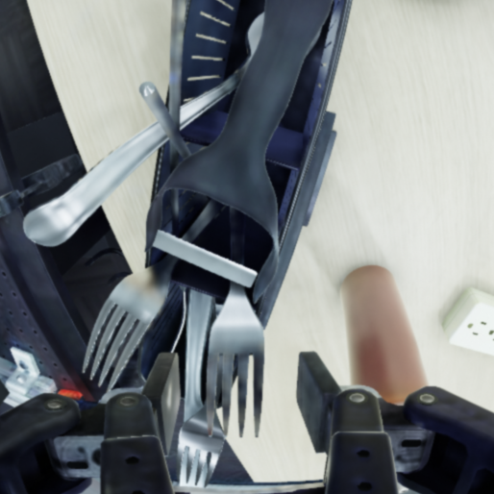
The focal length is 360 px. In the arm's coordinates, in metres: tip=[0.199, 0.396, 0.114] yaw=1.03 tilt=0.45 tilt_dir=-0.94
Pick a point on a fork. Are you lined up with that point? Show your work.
Fork: at (237, 314)
Spot straight below the gripper: (251, 311)
Error right in the picture ≈ -0.006 m
Error up in the picture ≈ -0.001 m
Picture right, in the arm's axes = (cos(yaw), sin(yaw)) = (cos(1.03), sin(1.03)) = (0.515, 0.857)
Picture up, in the arm's axes = (-sin(yaw), cos(yaw)) = (-0.857, 0.515)
Move = error right × picture right + error up × picture up = -0.006 × (0.515, 0.857) + (-0.001) × (-0.857, 0.515) = (-0.002, -0.006) m
Goal = tip + move = (0.199, 0.396) + (-0.002, -0.006) = (0.197, 0.390) m
Distance to move = √((-0.002)² + (-0.006)²) = 0.006 m
Lined up (within 0.02 m)? 0.006 < 0.02, so yes
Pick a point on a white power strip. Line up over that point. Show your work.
White power strip: at (490, 330)
Spot straight below the gripper: (251, 311)
Error right in the picture ≈ 0.208 m
Error up in the picture ≈ -0.085 m
Picture right, in the arm's axes = (cos(yaw), sin(yaw)) = (cos(1.03), sin(1.03)) = (0.515, 0.857)
Picture up, in the arm's axes = (-sin(yaw), cos(yaw)) = (-0.857, 0.515)
Move = error right × picture right + error up × picture up = 0.208 × (0.515, 0.857) + (-0.085) × (-0.857, 0.515) = (0.180, 0.134) m
Goal = tip + move = (0.199, 0.396) + (0.180, 0.134) = (0.379, 0.530) m
Distance to move = √(0.180² + 0.134²) = 0.224 m
Lined up to begin with (within 0.02 m)? 0.224 ≥ 0.02, so no
